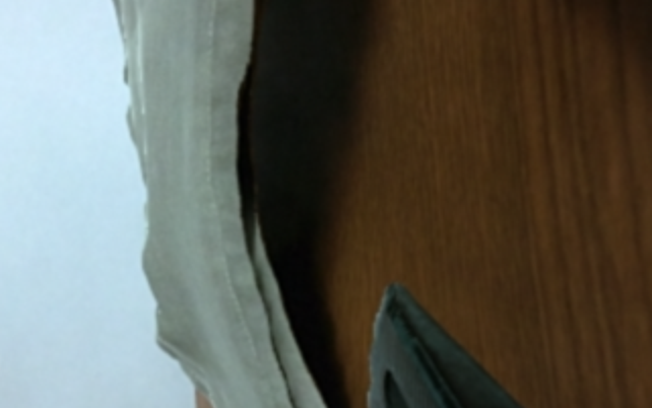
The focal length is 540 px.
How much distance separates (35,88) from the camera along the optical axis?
1.382 feet

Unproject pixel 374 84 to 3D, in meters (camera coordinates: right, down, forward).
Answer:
(0.014, -0.038, 0.183)

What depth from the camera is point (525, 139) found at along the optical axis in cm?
12.9

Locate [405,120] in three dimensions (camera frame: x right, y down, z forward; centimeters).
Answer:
(2.2, -2.4, 16.8)

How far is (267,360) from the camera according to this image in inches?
7.13

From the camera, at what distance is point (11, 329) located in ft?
1.283

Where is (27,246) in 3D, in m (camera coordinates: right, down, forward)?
(-0.244, 0.035, 0.404)

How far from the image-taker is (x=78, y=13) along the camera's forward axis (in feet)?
1.456

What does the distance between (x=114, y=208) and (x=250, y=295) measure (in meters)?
0.307

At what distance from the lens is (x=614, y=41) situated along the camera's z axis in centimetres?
11.1

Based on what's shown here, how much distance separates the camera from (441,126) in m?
0.154

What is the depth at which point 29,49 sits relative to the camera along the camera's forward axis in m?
0.423

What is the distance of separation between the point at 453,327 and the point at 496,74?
0.211 feet

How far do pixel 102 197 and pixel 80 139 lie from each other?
0.172 feet

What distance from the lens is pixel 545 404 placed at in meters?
0.122

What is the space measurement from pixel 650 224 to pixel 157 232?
193mm
